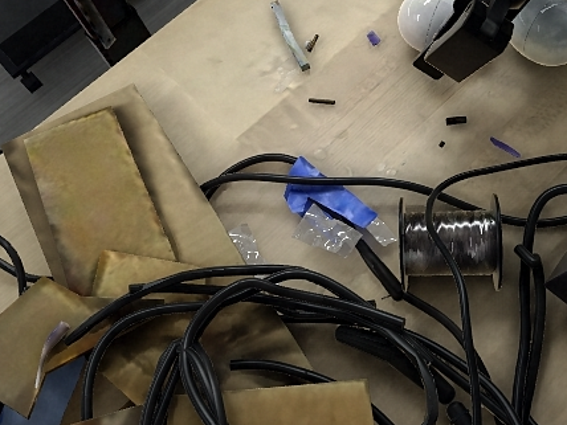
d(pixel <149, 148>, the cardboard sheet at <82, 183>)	5 cm
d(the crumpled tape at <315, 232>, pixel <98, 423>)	17 cm
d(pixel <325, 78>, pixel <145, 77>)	15 cm
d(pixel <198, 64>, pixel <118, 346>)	24 cm
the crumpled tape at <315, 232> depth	40 cm
